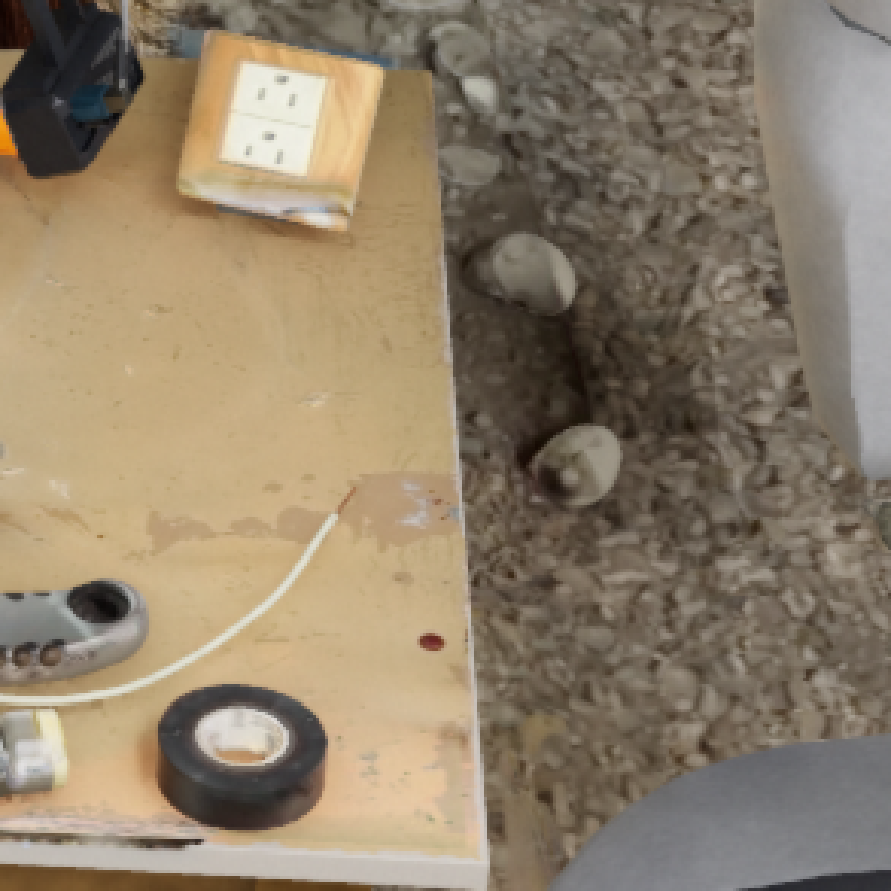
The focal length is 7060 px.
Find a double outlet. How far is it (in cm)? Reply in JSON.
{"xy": [256, 110], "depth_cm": 271.8}
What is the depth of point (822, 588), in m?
3.684
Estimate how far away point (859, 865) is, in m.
2.920
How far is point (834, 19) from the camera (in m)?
2.435
